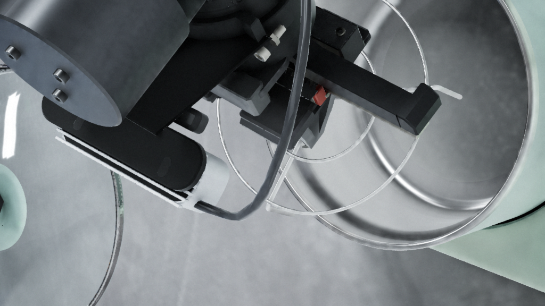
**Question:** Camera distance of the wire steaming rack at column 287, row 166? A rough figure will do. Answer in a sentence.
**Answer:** The wire steaming rack at column 287, row 166 is at a depth of 66 centimetres.

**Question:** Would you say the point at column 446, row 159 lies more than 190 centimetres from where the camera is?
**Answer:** No.

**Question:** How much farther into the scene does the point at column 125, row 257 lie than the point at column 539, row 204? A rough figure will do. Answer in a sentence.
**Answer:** The additional distance from the camera to the point at column 125, row 257, beyond the point at column 539, row 204, is 24 centimetres.

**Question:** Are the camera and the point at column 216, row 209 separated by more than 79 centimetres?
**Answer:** No.

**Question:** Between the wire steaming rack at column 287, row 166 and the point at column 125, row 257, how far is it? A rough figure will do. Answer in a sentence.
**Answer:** distance from the point at column 125, row 257 to the wire steaming rack at column 287, row 166 is roughly 36 centimetres

